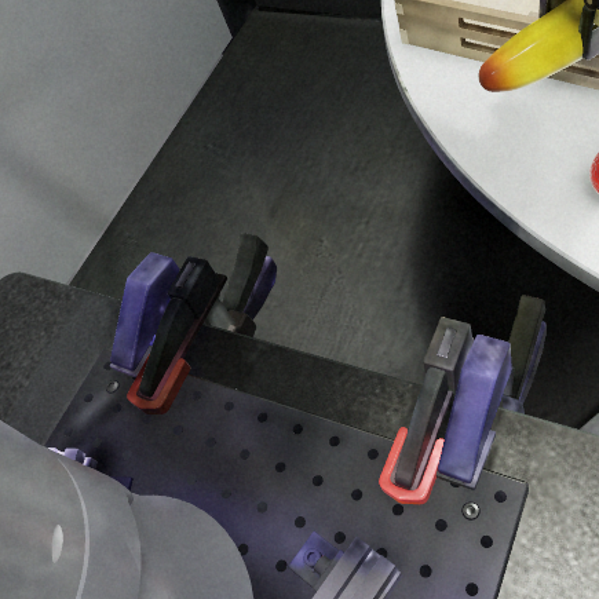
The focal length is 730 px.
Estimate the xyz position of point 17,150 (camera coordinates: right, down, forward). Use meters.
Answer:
(-0.550, -0.291, 1.444)

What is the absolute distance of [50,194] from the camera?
60.72 inches

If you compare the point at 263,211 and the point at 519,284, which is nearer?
the point at 519,284

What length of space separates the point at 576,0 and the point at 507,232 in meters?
1.018

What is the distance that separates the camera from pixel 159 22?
5.595ft

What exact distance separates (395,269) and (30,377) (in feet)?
3.212

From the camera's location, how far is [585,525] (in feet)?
1.264

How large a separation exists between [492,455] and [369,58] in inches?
60.57

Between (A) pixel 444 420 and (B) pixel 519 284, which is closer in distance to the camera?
(A) pixel 444 420

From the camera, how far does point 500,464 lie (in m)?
0.415

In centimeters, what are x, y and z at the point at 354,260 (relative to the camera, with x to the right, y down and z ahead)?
(11.3, -7.9, 147.6)

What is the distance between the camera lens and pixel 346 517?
0.412 metres

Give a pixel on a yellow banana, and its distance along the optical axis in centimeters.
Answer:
(533, 53), 42.1 centimeters

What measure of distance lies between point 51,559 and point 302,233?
4.368 ft

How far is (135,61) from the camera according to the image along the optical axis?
166.8cm

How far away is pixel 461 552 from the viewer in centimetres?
38.4

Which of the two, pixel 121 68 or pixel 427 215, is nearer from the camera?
pixel 427 215

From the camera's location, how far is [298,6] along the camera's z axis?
194.9cm
